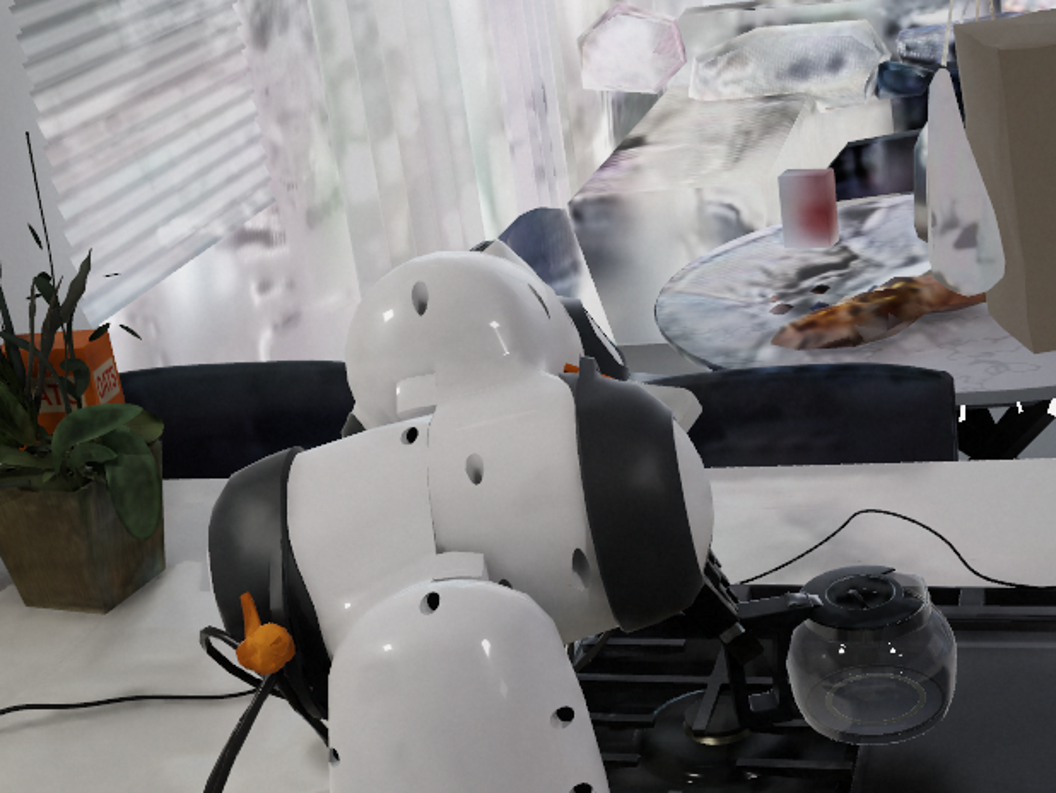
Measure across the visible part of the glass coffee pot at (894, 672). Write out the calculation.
True span ≈ 16.5 cm
Edges: (724, 655), (956, 655)
Apparent span = 956 − 724 = 232 px
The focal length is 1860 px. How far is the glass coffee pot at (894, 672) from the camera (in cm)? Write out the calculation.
Distance = focal length × true span / apparent span = 1860 × 16.5 / 232 = 132.3 cm
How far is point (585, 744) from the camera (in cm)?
69.9
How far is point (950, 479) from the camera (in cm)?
188.6
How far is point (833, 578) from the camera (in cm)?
137.5
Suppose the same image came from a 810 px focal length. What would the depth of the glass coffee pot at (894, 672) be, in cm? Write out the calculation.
Distance = focal length × true span / apparent span = 810 × 16.5 / 232 = 57.6 cm
